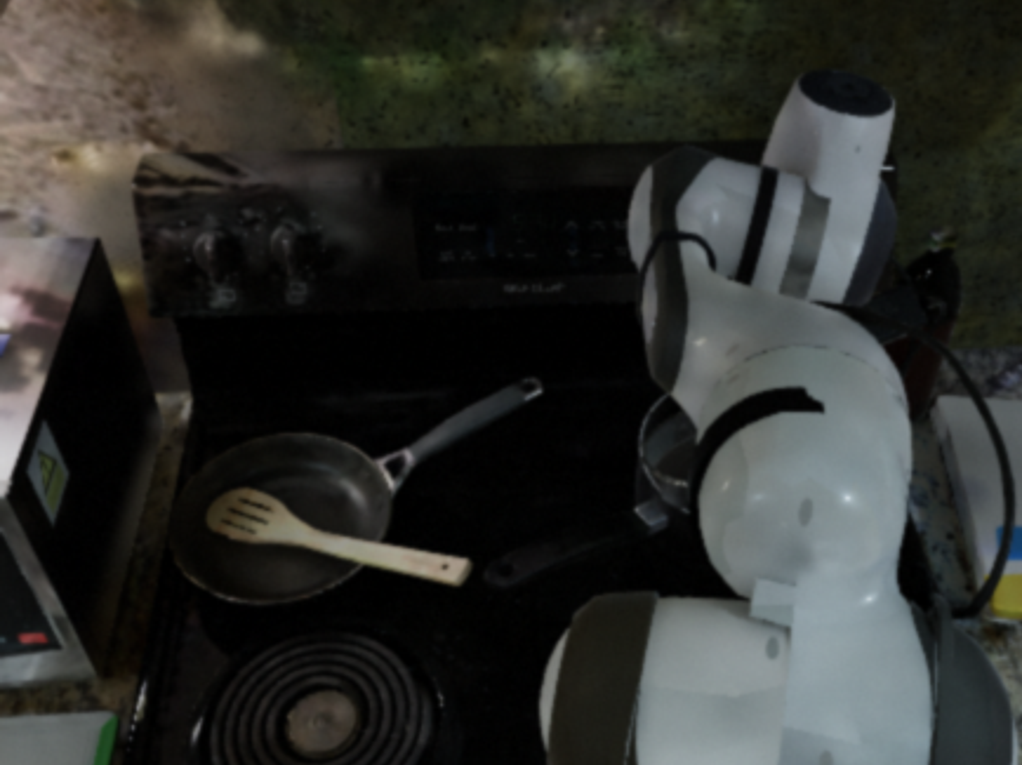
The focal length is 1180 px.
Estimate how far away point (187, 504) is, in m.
1.17
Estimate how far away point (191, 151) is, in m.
1.18
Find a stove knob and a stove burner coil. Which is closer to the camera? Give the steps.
Stove knob: pixel (304, 245), depth ≈ 114.4 cm
Stove burner coil: pixel (304, 728), depth ≈ 103.7 cm
Depths: 103.7 < 114.4
Answer: stove burner coil
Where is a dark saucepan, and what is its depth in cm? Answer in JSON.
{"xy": [568, 549], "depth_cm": 106.8}
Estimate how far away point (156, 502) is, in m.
1.29
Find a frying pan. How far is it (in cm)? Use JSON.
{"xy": [314, 467], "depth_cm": 123.2}
